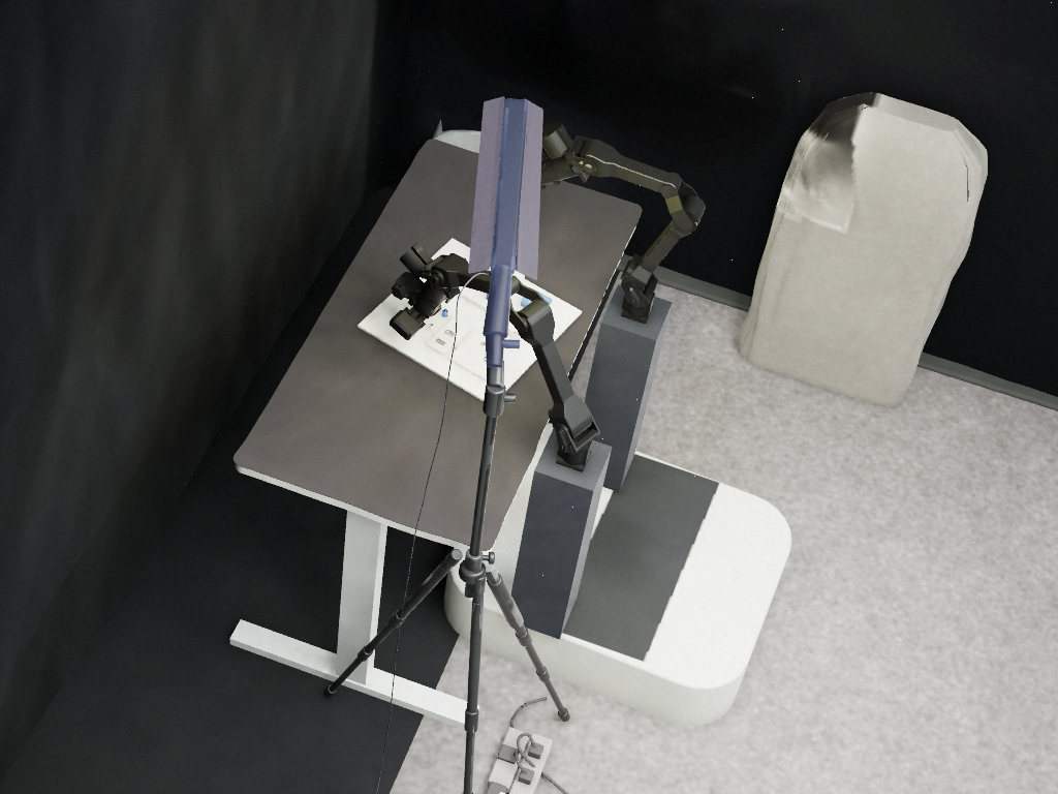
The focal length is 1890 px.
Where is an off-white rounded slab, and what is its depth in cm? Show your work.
Location: (817, 292)
Opposite edges: (773, 214), (954, 274)
Size in the image = √((954 − 773)² + (274 − 214)²) = 191 px
True size ≈ 51.1 cm
Distance from the camera = focal length × true size / size in the image = 1890 × 51.1 / 191 = 505.6 cm
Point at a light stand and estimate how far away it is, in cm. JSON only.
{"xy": [523, 210], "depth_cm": 371.7}
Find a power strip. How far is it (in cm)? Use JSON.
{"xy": [541, 747], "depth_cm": 456.2}
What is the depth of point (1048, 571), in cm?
517.7
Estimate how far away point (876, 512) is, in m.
5.244
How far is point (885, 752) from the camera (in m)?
4.733
